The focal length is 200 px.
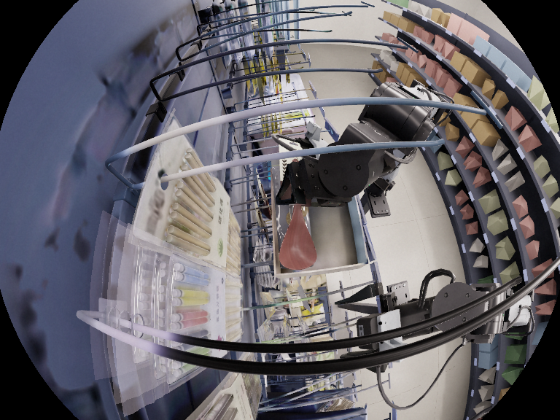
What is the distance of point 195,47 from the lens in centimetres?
30.0

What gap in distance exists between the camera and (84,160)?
0.126 meters

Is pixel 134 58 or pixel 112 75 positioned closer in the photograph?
pixel 112 75

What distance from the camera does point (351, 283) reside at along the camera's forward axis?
4.793 ft

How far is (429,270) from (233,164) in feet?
6.538

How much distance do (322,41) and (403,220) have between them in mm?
1878

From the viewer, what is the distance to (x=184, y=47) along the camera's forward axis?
327 millimetres

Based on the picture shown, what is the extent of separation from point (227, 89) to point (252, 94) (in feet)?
2.618

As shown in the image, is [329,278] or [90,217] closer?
[90,217]

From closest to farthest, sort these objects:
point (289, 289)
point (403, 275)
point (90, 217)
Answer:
point (90, 217) < point (289, 289) < point (403, 275)

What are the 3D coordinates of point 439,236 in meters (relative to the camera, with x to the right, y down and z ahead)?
(1.581, 0.264, 1.540)

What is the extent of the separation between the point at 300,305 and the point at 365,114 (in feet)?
4.172

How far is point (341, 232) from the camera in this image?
1.367 ft

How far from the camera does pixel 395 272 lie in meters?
1.459

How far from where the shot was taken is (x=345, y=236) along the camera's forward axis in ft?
1.351

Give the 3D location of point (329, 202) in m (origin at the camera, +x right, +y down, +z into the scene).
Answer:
(0.079, -0.012, 0.310)

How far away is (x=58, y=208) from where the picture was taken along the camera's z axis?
95mm
